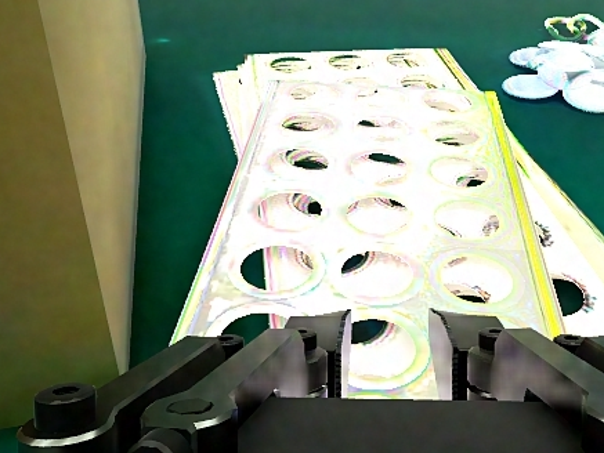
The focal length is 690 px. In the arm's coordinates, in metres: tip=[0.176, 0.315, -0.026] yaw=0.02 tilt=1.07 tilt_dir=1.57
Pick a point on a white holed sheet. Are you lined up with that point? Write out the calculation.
White holed sheet: at (208, 304)
Where the gripper would land if lowered vertically: (384, 385)
Offset right in the picture ~ -0.057 m
Offset up in the picture ~ 0.022 m
Picture right, in the arm's axes = (cos(yaw), sin(yaw)) = (cos(0.02), sin(0.02)) = (1.000, 0.020)
Picture up, in the arm's axes = (-sin(yaw), cos(yaw)) = (-0.020, 1.000)
Move = offset right * picture right + offset up * picture up = -0.057 * (1.000, 0.020) + 0.022 * (-0.020, 1.000) = (-0.057, 0.021) m
New position = tip + move = (0.176, 0.315) + (-0.057, 0.021) = (0.119, 0.336) m
Length of the move = sqrt((-0.057)**2 + 0.021**2) = 0.061 m
Lined up (within 0.02 m)? 0.061 >= 0.02, so no
